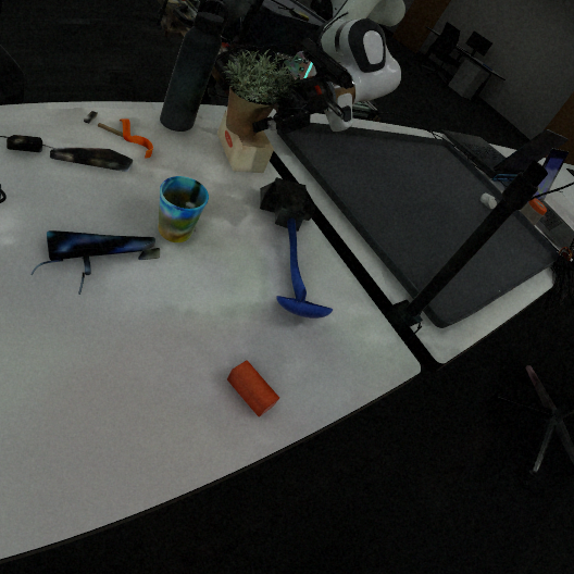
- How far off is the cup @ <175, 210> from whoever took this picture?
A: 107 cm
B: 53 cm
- B
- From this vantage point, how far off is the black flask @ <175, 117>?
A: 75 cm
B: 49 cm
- A
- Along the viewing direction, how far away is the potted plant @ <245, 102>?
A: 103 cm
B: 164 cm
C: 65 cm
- C
